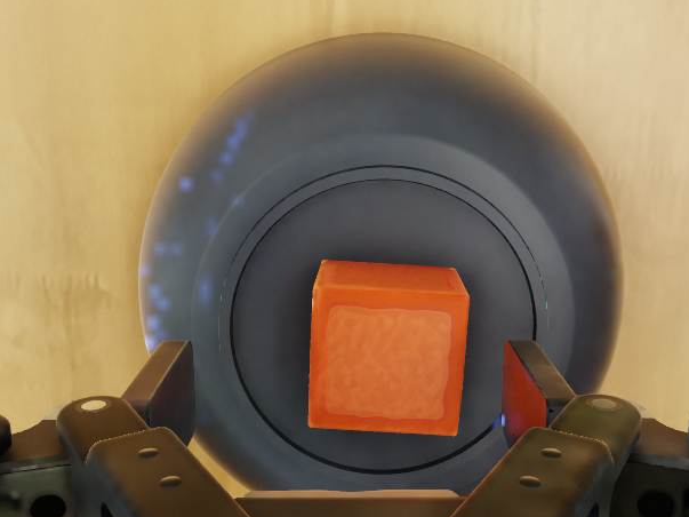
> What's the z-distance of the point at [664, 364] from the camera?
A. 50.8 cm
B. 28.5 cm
B.
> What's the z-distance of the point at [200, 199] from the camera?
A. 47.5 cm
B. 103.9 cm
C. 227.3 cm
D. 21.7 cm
D.
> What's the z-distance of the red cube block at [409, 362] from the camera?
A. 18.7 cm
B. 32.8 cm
A.
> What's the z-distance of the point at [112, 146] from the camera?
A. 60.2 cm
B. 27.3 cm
B.
